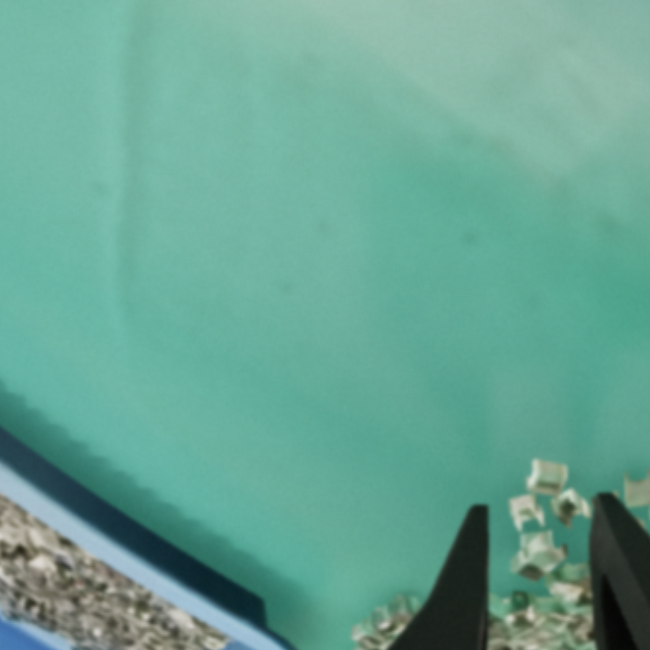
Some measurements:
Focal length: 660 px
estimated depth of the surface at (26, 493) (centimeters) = 12.9
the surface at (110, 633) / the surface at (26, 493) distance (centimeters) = 6.9
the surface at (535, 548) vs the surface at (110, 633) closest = surface at (535, 548)
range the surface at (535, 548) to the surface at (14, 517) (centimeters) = 12.7
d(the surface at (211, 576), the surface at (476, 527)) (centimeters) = 8.1
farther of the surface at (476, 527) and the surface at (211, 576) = surface at (211, 576)
